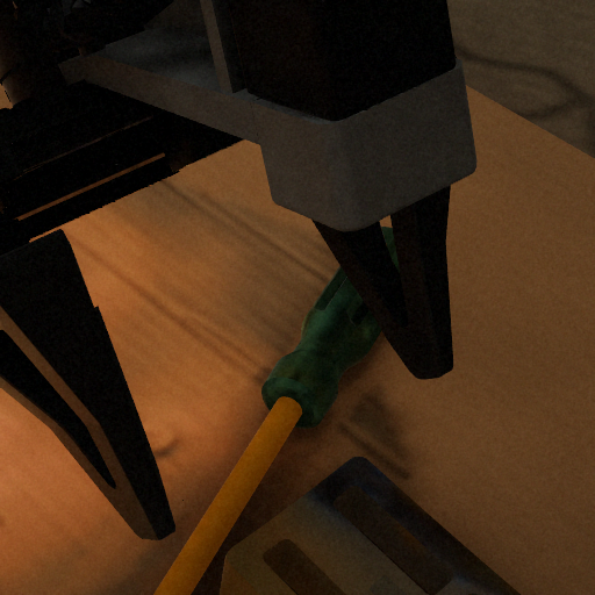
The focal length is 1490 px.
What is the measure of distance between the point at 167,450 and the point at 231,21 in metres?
0.26

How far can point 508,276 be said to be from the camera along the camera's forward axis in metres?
0.57

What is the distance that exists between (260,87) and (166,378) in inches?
10.54

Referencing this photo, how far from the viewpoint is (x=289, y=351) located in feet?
1.76

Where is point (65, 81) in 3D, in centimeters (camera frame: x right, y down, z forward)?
(-5.1, -4.7, 32.8)

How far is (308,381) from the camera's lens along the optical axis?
1.616ft

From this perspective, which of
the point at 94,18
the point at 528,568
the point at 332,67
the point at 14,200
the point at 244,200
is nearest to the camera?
the point at 332,67

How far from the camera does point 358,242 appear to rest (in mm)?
390

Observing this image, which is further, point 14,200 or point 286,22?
point 14,200

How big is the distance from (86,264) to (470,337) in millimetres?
150

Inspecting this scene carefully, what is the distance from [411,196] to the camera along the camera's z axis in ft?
0.89

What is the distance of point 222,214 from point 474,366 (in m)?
0.13

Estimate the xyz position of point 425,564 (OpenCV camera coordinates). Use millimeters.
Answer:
(38, 80, 447)

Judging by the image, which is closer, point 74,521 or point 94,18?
point 94,18

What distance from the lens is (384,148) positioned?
0.26 m

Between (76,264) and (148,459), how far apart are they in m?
0.05

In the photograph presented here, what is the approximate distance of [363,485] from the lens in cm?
45.9

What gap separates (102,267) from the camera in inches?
22.57

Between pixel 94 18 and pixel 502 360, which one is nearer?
pixel 94 18

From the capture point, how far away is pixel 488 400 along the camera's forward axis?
0.52 m

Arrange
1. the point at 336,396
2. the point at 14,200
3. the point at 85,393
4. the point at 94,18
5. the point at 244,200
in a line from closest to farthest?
the point at 94,18, the point at 85,393, the point at 14,200, the point at 336,396, the point at 244,200

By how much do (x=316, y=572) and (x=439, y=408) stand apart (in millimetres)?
99

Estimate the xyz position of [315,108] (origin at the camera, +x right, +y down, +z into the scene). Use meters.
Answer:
(0.003, -0.033, 0.259)
